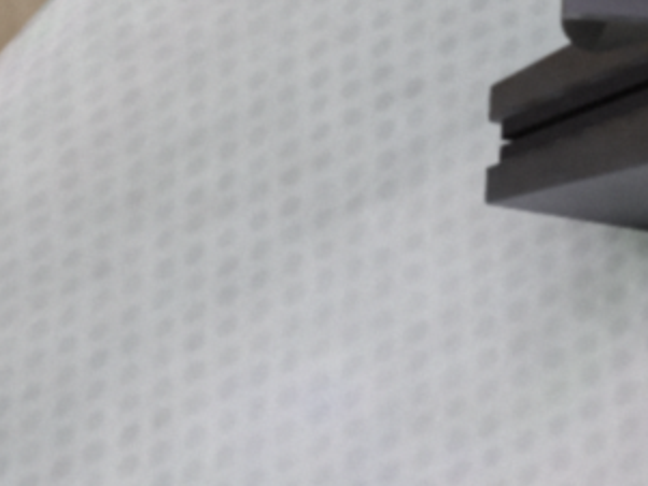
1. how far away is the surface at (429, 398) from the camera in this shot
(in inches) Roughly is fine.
Roughly 16 inches
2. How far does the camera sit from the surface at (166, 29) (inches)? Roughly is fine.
Roughly 18 inches
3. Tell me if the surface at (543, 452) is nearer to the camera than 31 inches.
Yes
